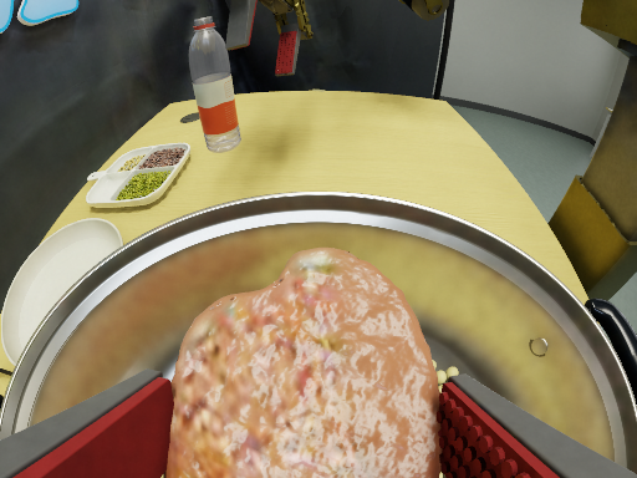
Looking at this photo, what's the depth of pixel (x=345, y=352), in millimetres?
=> Roughly 65 millimetres
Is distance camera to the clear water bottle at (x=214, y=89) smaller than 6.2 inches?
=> No
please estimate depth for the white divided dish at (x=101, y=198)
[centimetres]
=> Roughly 35.4 centimetres
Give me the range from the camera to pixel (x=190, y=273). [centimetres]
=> Roughly 13.1 centimetres
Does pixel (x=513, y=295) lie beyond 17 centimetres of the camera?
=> No
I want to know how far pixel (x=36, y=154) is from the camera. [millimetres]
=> Roughly 302 millimetres
